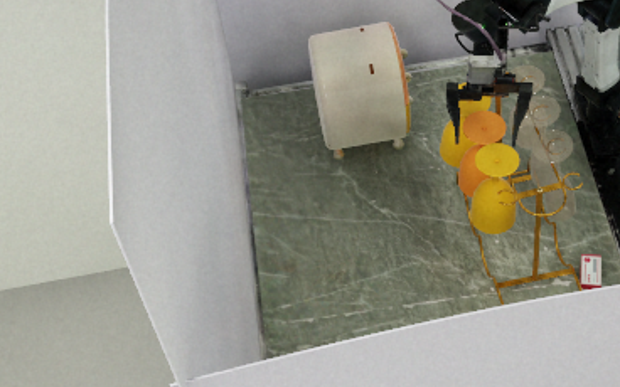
more distant: the point at (x=420, y=32) or the gold wine glass rack @ (x=534, y=268)	the point at (x=420, y=32)
sensor-to-clear wine glass @ (x=558, y=142) distance	6.6 ft
more distant of the point at (x=83, y=357) / the point at (x=267, y=325)	the point at (x=83, y=357)
the yellow plastic wine glass @ (x=489, y=209) distance from viewpoint	6.8 ft
